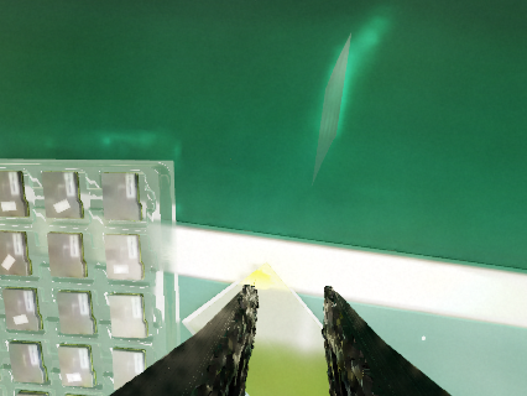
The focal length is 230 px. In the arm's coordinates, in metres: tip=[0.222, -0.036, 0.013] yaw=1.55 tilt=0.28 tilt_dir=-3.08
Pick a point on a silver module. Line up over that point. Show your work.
Silver module: at (129, 323)
Where the gripper would land: (292, 252)
Error right in the picture ~ -0.108 m
Error up in the picture ~ -0.050 m
Picture right, in the arm's axes = (cos(yaw), sin(yaw)) = (cos(1.55), sin(1.55)) = (0.021, 1.000)
Picture up, in the arm's axes = (-sin(yaw), cos(yaw)) = (-1.000, 0.021)
Move = error right * picture right + error up * picture up = -0.108 * (0.021, 1.000) + (-0.050) * (-1.000, 0.021) = (0.048, -0.109) m
New position = tip + move = (0.222, -0.036) + (0.048, -0.109) = (0.270, -0.145) m
Length of the move = sqrt(0.048**2 + (-0.109)**2) = 0.119 m
Lined up already (within 0.02 m)? 0.119 >= 0.02, so no
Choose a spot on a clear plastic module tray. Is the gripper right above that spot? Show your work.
Clear plastic module tray: at (161, 266)
Where the gripper would land: (292, 252)
Error right in the picture ~ -0.085 m
Error up in the picture ~ -0.010 m
Picture right, in the arm's axes = (cos(yaw), sin(yaw)) = (cos(1.55), sin(1.55)) = (0.021, 1.000)
Picture up, in the arm's axes = (-sin(yaw), cos(yaw)) = (-1.000, 0.021)
Move = error right * picture right + error up * picture up = -0.085 * (0.021, 1.000) + (-0.010) * (-1.000, 0.021) = (0.008, -0.085) m
New position = tip + move = (0.222, -0.036) + (0.008, -0.085) = (0.230, -0.121) m
Length of the move = sqrt(0.008**2 + (-0.085)**2) = 0.085 m
Lined up (within 0.02 m)? 0.085 >= 0.02, so no
